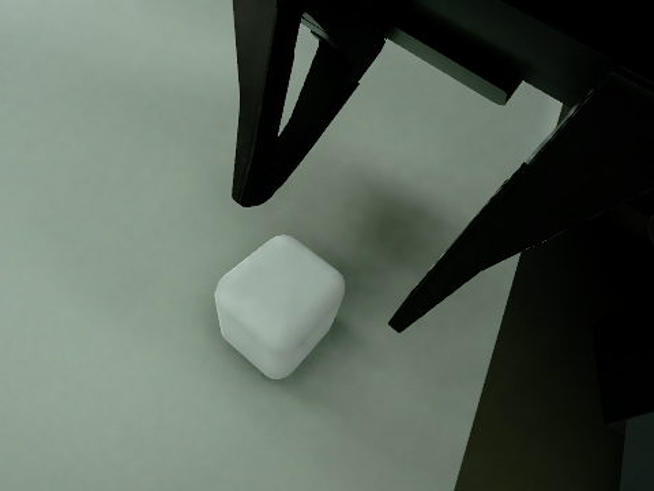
How far from the camera would you say the white rounded cube located at x=269, y=325 is? [millimeters] -> 100
As seen in the photo, which lies farther from the camera: point x=402, y=448 or point x=514, y=100? -> point x=514, y=100
What's the distance to point x=305, y=172 from the camera position? [millimeters] -> 195
In this picture, how far from the camera is point x=530, y=183? [millimeters] -> 66
Tell me the distance from the viewpoint to point x=81, y=463. [millimeters] -> 108
Estimate the camera's range to point x=346, y=352. [millimeters] -> 139
Tell me how far into the scene point x=175, y=60 sits, measured from the camera. [millimeters] -> 237
